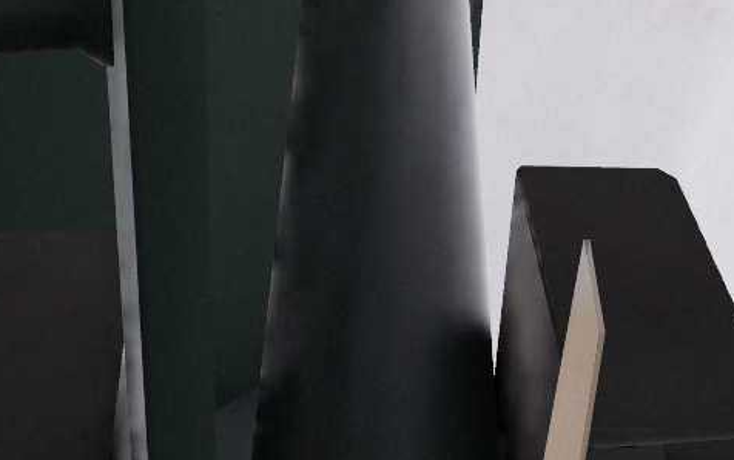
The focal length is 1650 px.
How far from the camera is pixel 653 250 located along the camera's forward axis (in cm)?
7.2

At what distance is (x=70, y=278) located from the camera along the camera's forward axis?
7.4 cm

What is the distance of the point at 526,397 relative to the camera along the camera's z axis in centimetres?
7.3

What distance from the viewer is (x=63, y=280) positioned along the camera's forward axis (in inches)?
2.91

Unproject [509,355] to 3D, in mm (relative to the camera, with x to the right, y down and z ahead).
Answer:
(7, 6, 78)

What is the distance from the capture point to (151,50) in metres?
0.031

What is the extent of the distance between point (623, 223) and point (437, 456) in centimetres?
1.4

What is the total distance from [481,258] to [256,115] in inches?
6.63

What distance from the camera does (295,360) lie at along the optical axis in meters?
0.075

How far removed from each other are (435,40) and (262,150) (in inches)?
6.18

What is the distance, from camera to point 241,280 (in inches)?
10.52

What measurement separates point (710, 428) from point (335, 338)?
19 millimetres

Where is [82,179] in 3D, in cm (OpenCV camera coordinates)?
(-4.4, -0.8, 25.5)

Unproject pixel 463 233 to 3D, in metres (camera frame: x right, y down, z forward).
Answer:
(0.005, 0.000, 0.084)

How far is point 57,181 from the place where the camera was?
255 millimetres

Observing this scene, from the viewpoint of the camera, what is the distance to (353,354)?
73 mm
